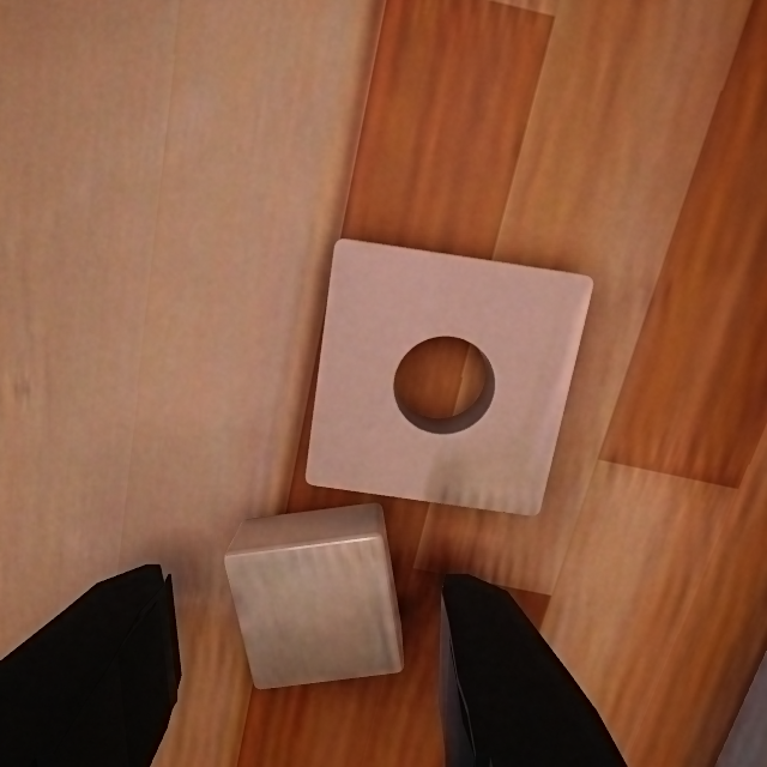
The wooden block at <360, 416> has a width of 0.04 metres.
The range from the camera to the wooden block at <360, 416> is 0.10 metres.
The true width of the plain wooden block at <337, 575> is 0.03 metres.
